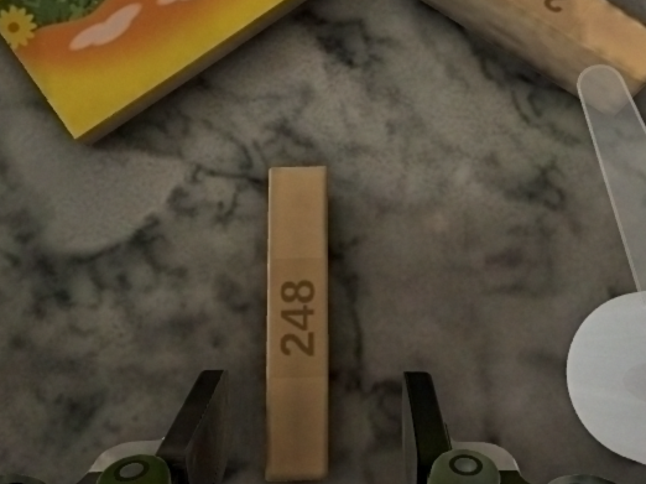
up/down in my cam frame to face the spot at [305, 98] Up, toward the spot at [305, 98].
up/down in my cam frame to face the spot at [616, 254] Up, toward the spot at [616, 254].
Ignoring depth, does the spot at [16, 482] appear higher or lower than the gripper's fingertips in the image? In the image, the spot at [16, 482] appears lower than the gripper's fingertips.
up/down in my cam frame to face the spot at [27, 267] Up, toward the spot at [27, 267].
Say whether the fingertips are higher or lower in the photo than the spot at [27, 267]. In the photo, the fingertips appear lower than the spot at [27, 267].
